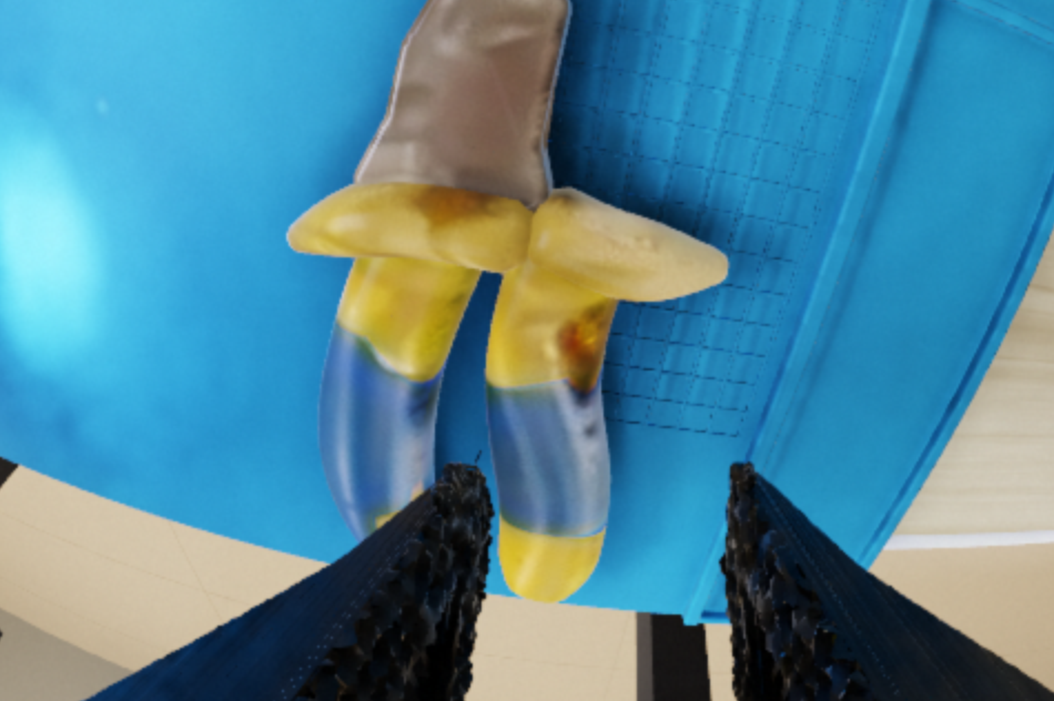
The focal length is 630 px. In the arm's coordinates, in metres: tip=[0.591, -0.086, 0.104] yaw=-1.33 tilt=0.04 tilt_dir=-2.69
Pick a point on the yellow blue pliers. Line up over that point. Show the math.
Yellow blue pliers: at (480, 209)
Where the gripper would land: (608, 362)
Error right in the picture ≈ -0.020 m
Error up in the picture ≈ 0.042 m
Picture right, in the arm's axes = (cos(yaw), sin(yaw)) = (cos(-1.33), sin(-1.33)) = (0.238, -0.971)
Picture up, in the arm's axes = (-sin(yaw), cos(yaw)) = (0.971, 0.238)
Move = error right × picture right + error up × picture up = -0.020 × (0.238, -0.971) + 0.042 × (0.971, 0.238) = (0.036, 0.029) m
New position = tip + move = (0.591, -0.086) + (0.036, 0.029) = (0.627, -0.057) m
Distance to move = √(0.036² + 0.029²) = 0.046 m
Lined up before the move (within 0.02 m)? 0.046 ≥ 0.02, so no
